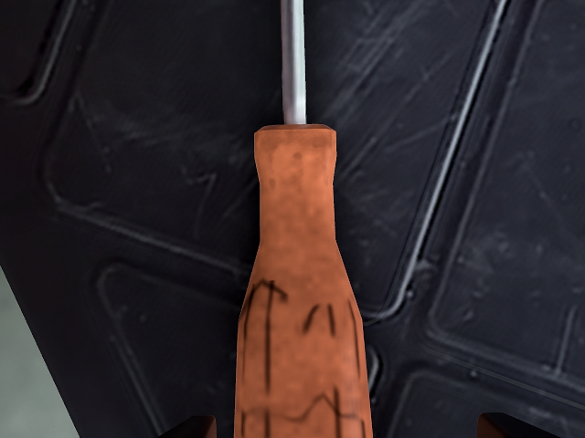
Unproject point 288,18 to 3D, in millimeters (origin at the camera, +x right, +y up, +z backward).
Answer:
(-1, 47, -141)

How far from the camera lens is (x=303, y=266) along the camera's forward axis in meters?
0.131

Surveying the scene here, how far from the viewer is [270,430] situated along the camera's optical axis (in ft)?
0.415

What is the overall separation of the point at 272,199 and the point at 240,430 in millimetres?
50

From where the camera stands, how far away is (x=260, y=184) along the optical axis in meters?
0.137

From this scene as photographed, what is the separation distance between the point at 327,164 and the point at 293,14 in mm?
37

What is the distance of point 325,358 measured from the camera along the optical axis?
0.419ft

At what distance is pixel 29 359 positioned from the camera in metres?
0.796

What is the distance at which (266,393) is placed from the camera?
127mm

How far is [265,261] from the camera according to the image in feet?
0.436

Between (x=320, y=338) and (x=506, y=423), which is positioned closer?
(x=506, y=423)

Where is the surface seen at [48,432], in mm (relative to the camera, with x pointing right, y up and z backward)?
(-319, -280, -798)

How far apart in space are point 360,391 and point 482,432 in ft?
0.108

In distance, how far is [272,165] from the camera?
0.134 meters

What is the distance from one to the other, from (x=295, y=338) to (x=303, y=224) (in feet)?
0.081

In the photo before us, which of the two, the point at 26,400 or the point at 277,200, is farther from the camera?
the point at 26,400
